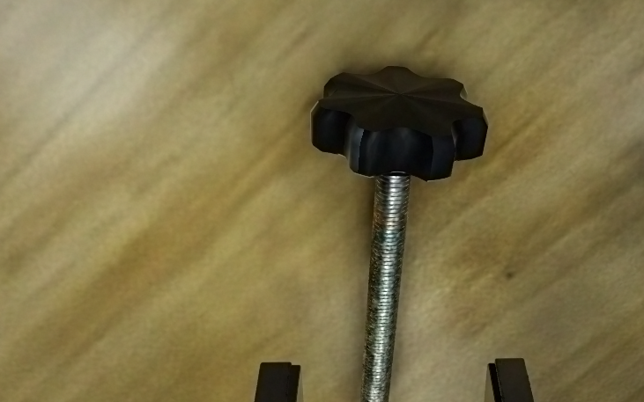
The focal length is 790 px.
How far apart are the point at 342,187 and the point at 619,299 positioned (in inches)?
3.17

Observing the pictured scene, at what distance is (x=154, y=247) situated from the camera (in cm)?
19.5

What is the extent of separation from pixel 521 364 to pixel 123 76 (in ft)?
0.344

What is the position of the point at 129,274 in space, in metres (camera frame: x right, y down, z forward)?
(-0.048, 0.018, 0.198)

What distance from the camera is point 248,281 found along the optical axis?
200mm

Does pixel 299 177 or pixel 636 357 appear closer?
pixel 299 177

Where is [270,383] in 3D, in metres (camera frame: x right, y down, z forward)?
(-0.009, 0.031, 0.134)

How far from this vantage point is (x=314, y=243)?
0.641 feet

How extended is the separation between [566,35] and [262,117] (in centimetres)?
7.1

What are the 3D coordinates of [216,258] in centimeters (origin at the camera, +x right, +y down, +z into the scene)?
(-2.6, 1.4, 19.7)

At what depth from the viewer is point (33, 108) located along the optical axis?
0.591 ft

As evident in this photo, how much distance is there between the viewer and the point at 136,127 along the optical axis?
0.182 metres

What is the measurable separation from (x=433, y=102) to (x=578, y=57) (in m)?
0.041

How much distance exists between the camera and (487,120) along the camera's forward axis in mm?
159

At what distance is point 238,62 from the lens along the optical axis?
6.94 inches

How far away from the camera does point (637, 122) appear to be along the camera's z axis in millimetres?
183

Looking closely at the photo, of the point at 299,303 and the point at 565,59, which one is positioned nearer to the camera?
the point at 565,59

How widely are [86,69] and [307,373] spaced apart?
3.78 inches

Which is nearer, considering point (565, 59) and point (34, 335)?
point (565, 59)

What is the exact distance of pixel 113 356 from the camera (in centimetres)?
20.9
